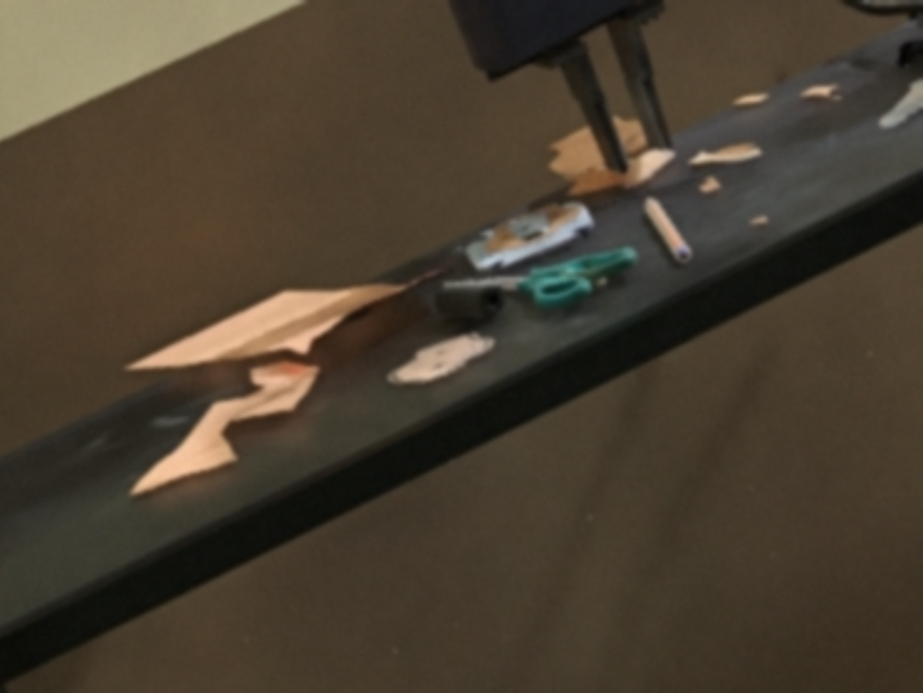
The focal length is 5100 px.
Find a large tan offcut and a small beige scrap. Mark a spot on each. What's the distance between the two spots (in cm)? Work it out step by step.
Large tan offcut: pixel (199, 446), depth ~ 292.3 cm
Small beige scrap: pixel (461, 350), depth ~ 292.4 cm
Gap in the image plane ~ 16.0 cm
Depth gap = 292.4 - 292.3 = 0.1 cm
Distance = sqrt(gap in the image plane**2 + depth gap**2) = sqrt(16.0**2 + 0.1**2) = 16.0 cm
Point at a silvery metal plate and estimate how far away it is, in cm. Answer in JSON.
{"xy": [478, 256], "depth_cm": 310.8}
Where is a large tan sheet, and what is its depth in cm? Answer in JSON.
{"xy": [288, 313], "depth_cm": 315.1}
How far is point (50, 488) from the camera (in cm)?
297.8
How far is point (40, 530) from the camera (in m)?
2.899
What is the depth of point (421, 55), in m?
3.258
